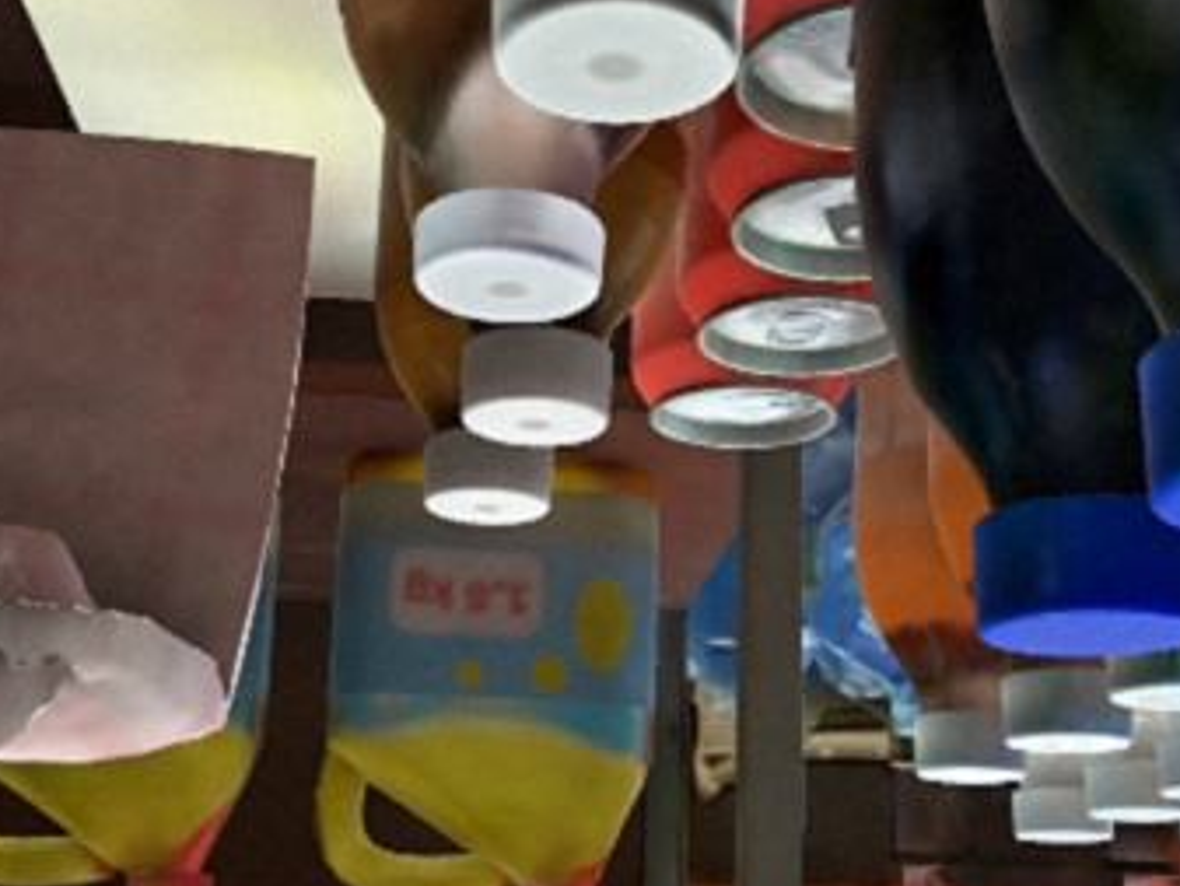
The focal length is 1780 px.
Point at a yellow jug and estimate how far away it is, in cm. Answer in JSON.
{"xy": [551, 695], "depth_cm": 81.6}
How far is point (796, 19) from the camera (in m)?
0.312
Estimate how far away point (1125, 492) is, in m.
0.231
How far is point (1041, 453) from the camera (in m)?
0.234
